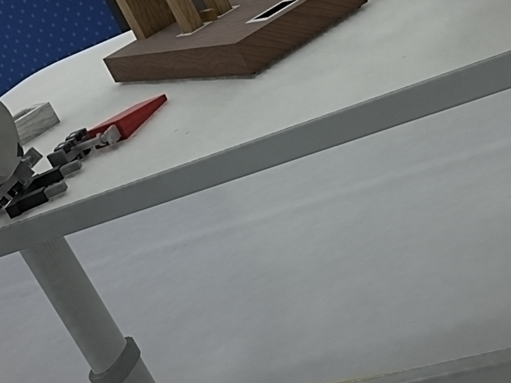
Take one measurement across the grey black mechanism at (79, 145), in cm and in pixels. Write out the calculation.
Physical size: about 5.0 cm
Edge pixels: (48, 161), (116, 127)
Apparent size = sqrt((116 - 48)^2 + (161 - 127)^2) = 76 px
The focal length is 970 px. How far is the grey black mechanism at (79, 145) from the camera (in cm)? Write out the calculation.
Depth = focal length * physical size / apparent size = 970 * 5.0 / 76 = 63.8 cm
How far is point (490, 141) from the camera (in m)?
2.013
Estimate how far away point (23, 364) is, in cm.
206.3
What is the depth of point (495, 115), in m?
2.133
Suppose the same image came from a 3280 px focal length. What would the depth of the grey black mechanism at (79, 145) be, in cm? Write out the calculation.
Depth = focal length * physical size / apparent size = 3280 * 5.0 / 76 = 215.8 cm
